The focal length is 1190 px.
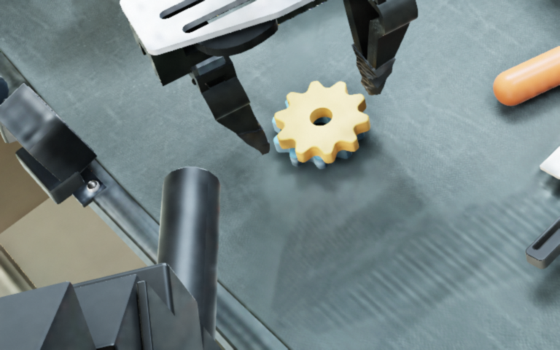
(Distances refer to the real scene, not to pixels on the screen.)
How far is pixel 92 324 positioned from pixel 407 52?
417mm

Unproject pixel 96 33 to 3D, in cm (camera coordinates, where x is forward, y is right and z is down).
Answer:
(76.3, -11.8, -9.1)

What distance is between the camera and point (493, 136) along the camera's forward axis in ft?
2.153

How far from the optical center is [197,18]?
553mm

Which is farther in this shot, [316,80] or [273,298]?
[316,80]

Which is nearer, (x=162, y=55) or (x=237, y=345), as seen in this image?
(x=162, y=55)

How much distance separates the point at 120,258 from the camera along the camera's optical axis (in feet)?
4.182

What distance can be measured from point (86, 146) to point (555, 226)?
10.43 inches

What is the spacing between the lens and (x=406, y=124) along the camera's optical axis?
673mm

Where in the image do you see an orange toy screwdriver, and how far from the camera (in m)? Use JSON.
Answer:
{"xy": [515, 84], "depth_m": 0.651}

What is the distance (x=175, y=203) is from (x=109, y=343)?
16.6cm

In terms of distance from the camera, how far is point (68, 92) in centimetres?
73.7

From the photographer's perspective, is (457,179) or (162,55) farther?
(457,179)

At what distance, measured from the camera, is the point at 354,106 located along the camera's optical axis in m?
0.663

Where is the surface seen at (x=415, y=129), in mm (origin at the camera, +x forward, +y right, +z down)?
(670, 76, -26)

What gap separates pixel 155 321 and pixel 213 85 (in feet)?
0.833

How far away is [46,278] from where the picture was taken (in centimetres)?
127.8

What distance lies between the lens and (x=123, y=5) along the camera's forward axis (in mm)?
567
